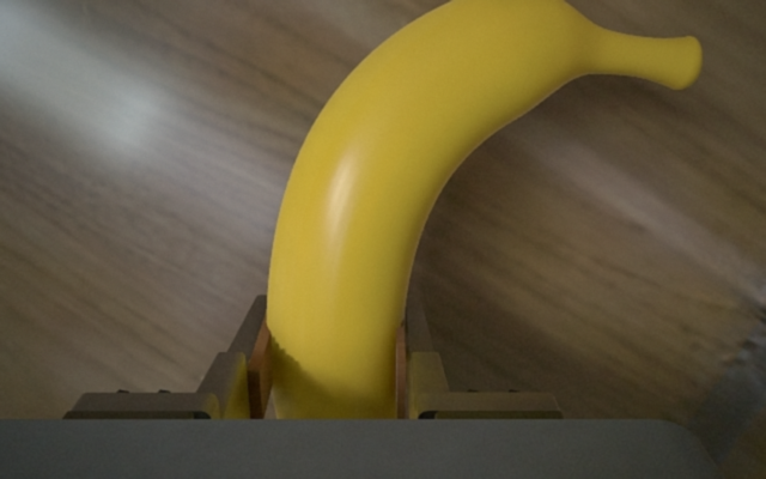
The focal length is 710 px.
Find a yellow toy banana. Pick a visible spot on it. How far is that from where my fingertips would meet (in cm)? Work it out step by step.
Where the fingertips would meet: pixel (338, 320), depth ≈ 20.3 cm
Yellow toy banana: pixel (408, 135), depth ≈ 16.8 cm
Forward = object depth - fingertip depth = 16.8 - 20.3 = -3.5 cm
Right of the fingertips ≈ 1.9 cm
Down from the fingertips ≈ -4.8 cm
Straight-line distance = sqrt(forward^2 + right^2 + down^2) = sqrt((-3.5)^2 + 1.9^2 + (-4.8)^2) = 6.2 cm
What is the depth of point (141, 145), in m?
0.243
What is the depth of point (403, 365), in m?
0.166
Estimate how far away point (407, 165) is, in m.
0.170
